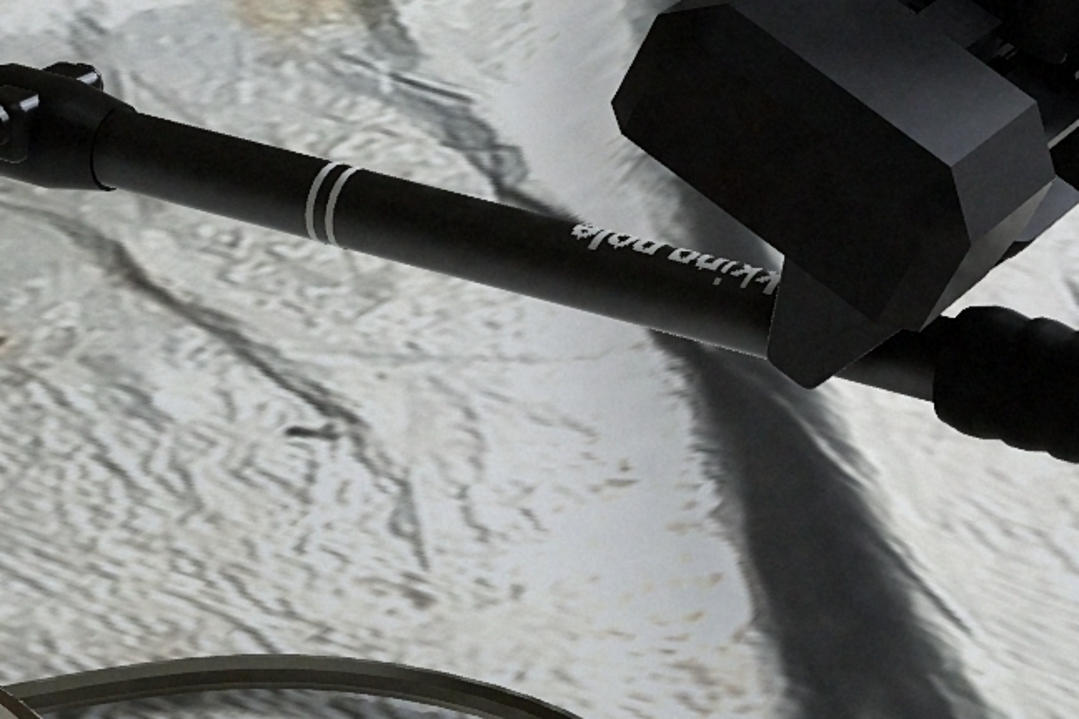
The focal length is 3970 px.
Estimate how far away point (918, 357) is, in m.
0.718
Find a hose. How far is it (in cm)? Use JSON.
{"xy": [515, 708], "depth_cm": 73.7}
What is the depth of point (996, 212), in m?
0.618
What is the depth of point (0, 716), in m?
0.615
